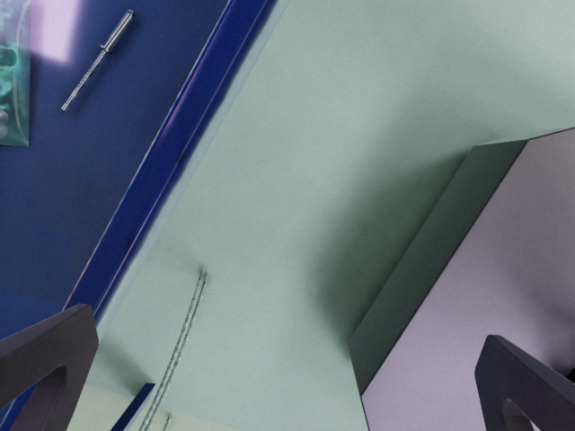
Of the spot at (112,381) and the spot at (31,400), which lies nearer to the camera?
the spot at (31,400)

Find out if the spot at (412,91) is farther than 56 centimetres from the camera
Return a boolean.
true

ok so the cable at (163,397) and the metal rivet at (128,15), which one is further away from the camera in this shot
the cable

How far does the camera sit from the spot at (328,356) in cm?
approximately 95.4 centimetres

